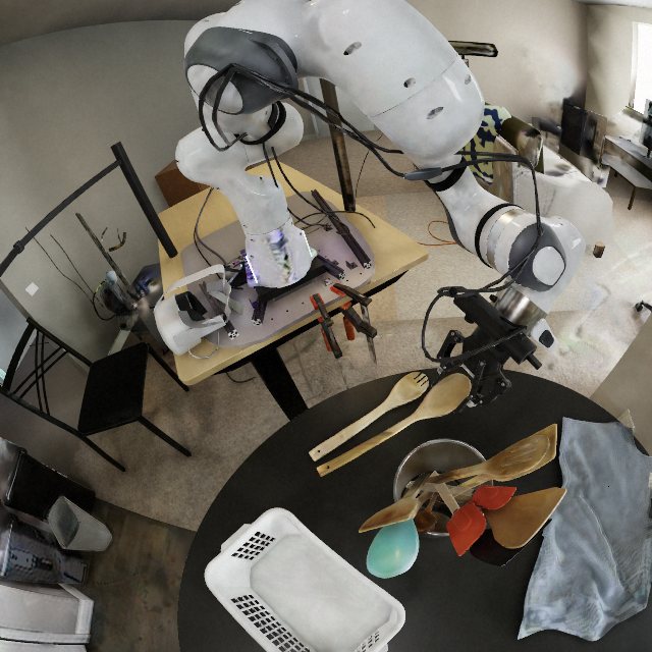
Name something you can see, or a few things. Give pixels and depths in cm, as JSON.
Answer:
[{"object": "headset", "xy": [182, 319], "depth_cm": 65.7}, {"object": "wooden spoon", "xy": [441, 401], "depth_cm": 52.3}, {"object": "white basket", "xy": [347, 606], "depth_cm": 40.2}, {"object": "chair", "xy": [126, 377], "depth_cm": 127.9}, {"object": "black turner", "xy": [494, 550], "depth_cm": 25.2}, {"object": "grey container", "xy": [68, 514], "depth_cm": 107.8}]

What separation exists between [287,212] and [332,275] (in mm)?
199

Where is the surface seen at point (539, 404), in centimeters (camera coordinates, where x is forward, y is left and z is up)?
(57.0, -45.8, -16.9)

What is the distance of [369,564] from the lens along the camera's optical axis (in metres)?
0.275

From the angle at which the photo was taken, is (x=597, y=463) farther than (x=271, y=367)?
No

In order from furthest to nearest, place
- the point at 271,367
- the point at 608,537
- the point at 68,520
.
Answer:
the point at 68,520 > the point at 271,367 > the point at 608,537

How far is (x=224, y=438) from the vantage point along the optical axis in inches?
59.28

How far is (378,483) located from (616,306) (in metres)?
2.061

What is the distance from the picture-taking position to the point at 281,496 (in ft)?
1.865

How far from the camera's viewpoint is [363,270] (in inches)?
30.38

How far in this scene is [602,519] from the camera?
368mm

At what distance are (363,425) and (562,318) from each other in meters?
1.621

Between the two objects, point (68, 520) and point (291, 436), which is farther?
point (68, 520)

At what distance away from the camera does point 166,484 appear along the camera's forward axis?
137.2 centimetres

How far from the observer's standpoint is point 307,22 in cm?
17.9

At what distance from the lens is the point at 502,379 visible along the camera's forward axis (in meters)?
0.446

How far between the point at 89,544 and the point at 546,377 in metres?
2.447

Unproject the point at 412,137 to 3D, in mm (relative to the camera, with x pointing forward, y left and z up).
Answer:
(241, -75, 165)
